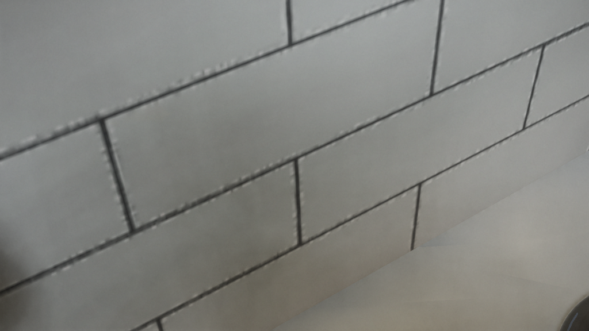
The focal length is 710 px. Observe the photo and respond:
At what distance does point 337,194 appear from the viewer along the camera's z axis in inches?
8.68

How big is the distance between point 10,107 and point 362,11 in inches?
3.47

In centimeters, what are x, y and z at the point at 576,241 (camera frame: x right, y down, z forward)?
(10.7, 2.9, 26.8)

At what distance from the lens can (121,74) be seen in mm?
152

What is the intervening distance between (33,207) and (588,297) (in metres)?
0.184

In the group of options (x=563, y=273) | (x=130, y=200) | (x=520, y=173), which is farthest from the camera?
(x=520, y=173)

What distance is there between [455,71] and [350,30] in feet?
0.164

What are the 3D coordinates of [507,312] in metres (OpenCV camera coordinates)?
(0.074, 0.051, 0.246)

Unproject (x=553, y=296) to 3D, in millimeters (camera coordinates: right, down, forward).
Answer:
(91, 46, 250)

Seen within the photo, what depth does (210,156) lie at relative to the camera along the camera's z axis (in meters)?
0.180

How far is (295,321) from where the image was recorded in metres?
0.247

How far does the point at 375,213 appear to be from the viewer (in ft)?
0.783

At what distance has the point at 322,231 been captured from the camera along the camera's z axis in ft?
0.746

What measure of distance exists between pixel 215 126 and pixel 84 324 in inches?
2.59

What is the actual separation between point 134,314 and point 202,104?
6.8cm

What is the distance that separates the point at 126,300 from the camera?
0.637 ft

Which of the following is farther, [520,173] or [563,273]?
[520,173]

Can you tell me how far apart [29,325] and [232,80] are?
81 millimetres

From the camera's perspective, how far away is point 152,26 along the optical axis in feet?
0.489

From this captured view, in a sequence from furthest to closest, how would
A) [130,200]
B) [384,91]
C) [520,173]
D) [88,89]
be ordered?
[520,173] → [384,91] → [130,200] → [88,89]

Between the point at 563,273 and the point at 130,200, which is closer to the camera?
the point at 130,200

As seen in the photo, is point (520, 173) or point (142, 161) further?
point (520, 173)

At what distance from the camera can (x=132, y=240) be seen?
0.182m
